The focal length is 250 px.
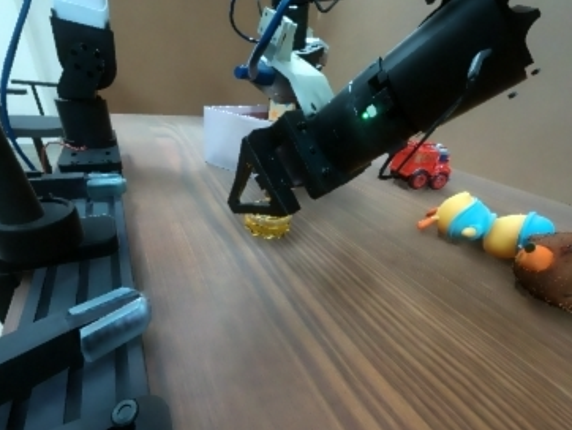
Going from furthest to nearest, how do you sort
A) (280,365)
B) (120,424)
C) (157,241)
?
(157,241) > (280,365) > (120,424)

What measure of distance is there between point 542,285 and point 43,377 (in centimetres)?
36.2

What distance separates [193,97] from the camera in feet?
2.942

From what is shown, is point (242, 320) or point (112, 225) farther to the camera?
point (112, 225)

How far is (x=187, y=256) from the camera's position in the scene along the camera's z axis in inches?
8.65

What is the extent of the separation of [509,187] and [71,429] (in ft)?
2.531

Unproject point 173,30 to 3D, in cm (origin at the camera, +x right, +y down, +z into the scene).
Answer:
(-35.9, -54.2, 79.1)

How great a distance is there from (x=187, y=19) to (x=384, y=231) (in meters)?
0.877

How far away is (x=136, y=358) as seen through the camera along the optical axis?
0.384 ft

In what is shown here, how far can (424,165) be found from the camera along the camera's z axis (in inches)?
19.38

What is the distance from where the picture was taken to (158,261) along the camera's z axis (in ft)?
0.678

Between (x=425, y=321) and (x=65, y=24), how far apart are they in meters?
0.466

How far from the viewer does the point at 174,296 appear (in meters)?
0.176

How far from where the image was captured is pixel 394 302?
0.218m

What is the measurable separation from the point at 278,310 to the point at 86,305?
0.406 feet

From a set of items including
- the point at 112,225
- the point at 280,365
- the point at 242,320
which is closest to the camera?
the point at 280,365

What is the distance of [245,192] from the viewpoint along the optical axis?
14.83 inches

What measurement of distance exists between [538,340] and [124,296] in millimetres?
296

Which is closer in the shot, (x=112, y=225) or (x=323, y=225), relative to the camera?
(x=112, y=225)

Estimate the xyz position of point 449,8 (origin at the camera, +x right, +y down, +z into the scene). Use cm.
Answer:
(7.8, -10.1, 15.5)

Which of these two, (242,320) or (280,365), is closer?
(280,365)

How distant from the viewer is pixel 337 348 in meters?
0.166

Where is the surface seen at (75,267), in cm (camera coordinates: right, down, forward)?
(-15.9, 4.1, 16.3)
